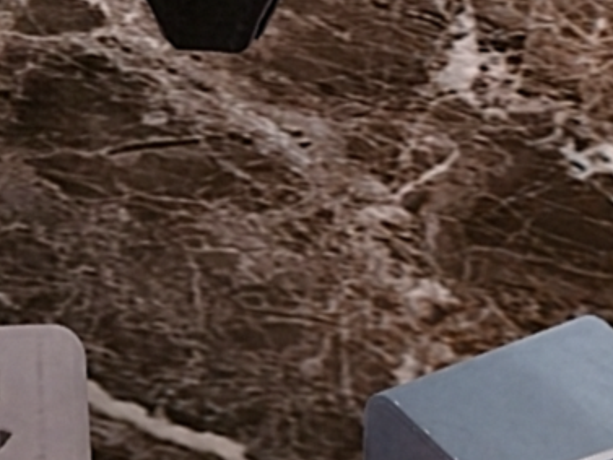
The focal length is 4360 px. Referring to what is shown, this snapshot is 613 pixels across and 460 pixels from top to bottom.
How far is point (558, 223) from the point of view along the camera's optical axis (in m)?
0.789

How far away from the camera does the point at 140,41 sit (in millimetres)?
839

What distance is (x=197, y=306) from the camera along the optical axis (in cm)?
76.7

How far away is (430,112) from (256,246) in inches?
2.14

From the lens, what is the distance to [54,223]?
788 mm

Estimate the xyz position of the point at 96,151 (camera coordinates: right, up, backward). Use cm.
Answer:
(-3.9, 1.4, -80.7)

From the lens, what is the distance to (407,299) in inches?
30.28

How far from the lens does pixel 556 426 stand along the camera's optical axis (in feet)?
2.275

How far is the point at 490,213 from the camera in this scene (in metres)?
0.791

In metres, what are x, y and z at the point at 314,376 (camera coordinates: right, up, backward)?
(0.001, -0.025, -0.751)

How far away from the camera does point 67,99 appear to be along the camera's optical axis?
82.2 centimetres

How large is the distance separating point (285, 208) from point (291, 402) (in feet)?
0.191

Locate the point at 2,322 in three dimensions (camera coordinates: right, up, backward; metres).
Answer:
(-0.053, -0.016, -0.763)

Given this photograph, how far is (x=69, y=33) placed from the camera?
84.1cm

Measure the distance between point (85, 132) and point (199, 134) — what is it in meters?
0.021
